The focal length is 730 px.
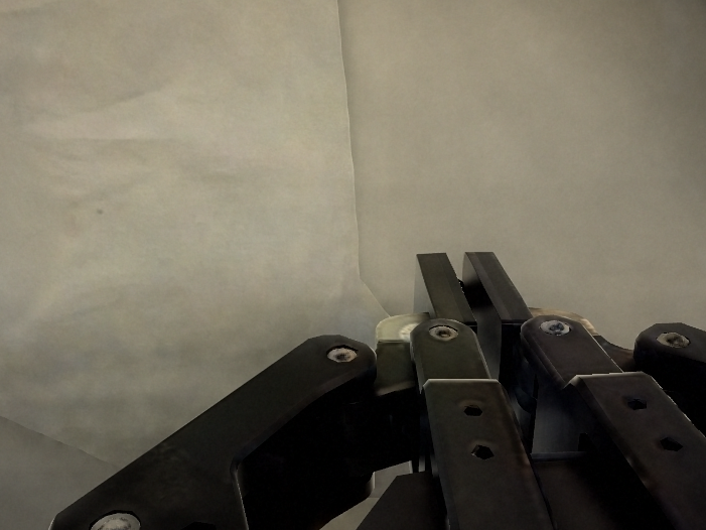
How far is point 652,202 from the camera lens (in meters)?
0.216

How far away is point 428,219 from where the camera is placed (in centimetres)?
21.6

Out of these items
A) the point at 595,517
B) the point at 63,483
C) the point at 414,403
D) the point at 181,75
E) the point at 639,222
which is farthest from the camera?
the point at 63,483

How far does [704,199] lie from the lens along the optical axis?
216 millimetres

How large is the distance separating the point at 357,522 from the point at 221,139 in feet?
0.469

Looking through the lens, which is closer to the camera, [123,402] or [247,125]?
[247,125]

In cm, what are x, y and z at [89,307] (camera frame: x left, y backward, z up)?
(8.0, -22.0, -1.3)

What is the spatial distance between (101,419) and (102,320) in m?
0.036

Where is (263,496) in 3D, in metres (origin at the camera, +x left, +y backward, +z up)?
(0.013, -0.108, -0.034)

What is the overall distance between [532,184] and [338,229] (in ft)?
0.190

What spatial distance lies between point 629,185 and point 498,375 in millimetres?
101

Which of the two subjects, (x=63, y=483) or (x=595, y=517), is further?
(x=63, y=483)

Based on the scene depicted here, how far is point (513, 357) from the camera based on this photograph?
137 mm

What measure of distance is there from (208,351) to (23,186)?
7.2cm

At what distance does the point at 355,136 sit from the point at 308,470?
106mm

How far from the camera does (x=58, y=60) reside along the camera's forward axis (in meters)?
0.192

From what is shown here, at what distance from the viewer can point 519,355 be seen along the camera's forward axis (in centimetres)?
13.2

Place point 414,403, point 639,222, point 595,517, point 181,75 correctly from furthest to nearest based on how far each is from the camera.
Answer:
1. point 639,222
2. point 181,75
3. point 414,403
4. point 595,517

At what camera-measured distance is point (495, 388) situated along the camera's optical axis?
0.103 metres

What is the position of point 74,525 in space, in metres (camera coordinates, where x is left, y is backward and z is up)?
(0.032, -0.085, -0.030)

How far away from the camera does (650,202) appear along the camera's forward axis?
21.6 cm

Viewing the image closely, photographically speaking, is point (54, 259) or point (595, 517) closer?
point (595, 517)

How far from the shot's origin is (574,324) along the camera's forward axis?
0.424 feet
